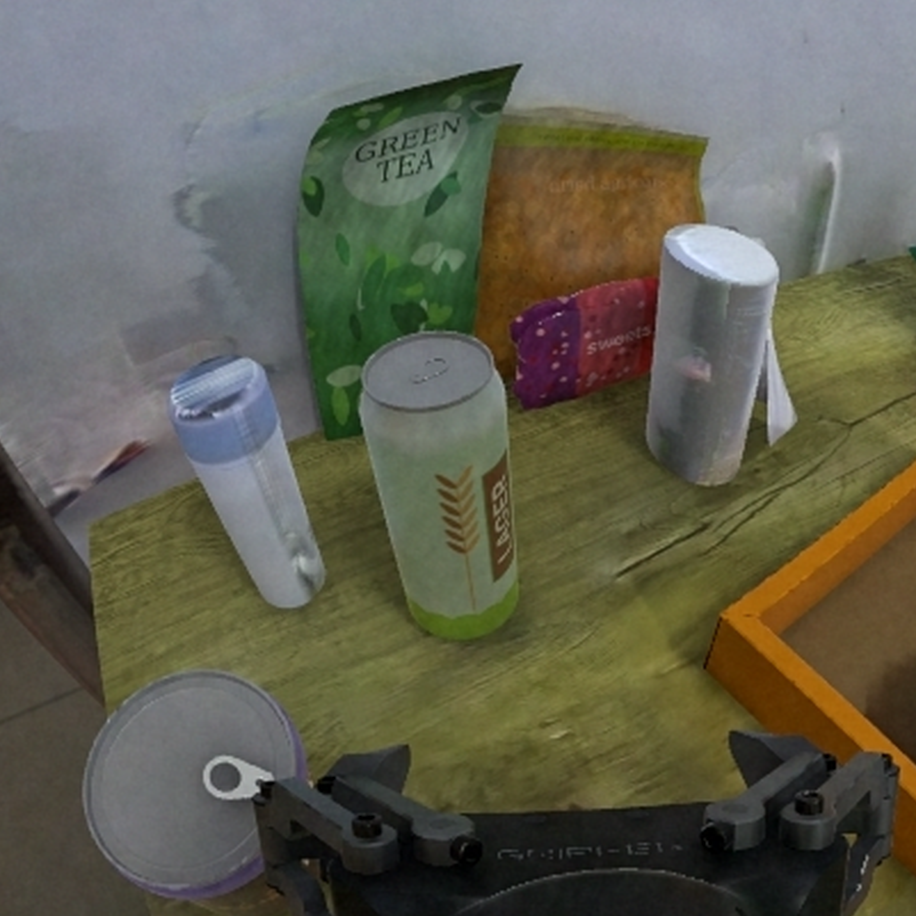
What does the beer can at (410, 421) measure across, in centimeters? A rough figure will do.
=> Approx. 6 centimeters.
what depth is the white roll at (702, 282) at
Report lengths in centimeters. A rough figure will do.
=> Approx. 37 centimeters.
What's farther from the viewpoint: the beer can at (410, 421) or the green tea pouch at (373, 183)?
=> The green tea pouch.
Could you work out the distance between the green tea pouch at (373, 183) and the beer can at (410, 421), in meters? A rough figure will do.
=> Approx. 0.20 meters.
